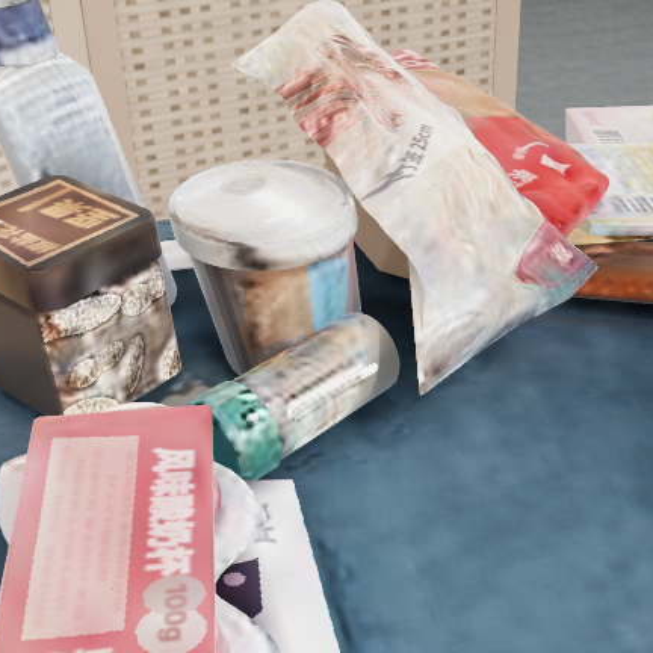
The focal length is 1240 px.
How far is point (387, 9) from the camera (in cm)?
135.9
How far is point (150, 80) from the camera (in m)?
1.27
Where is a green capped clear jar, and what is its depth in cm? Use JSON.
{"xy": [318, 386], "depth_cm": 49.7}
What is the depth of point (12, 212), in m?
0.51
